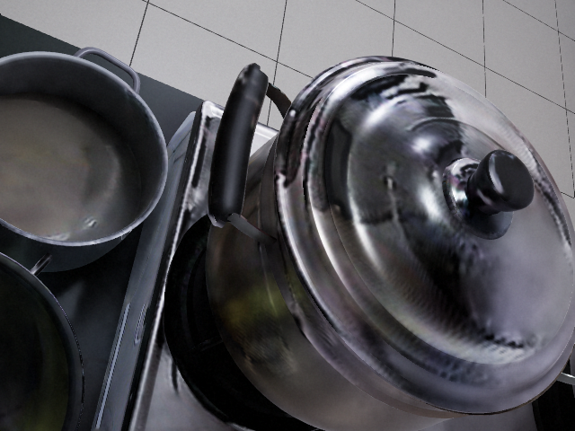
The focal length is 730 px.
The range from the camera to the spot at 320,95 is 20.0 in.
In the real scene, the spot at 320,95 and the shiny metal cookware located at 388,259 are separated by 5.0 in, point to point.
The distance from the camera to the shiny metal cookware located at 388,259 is 18.4 in.
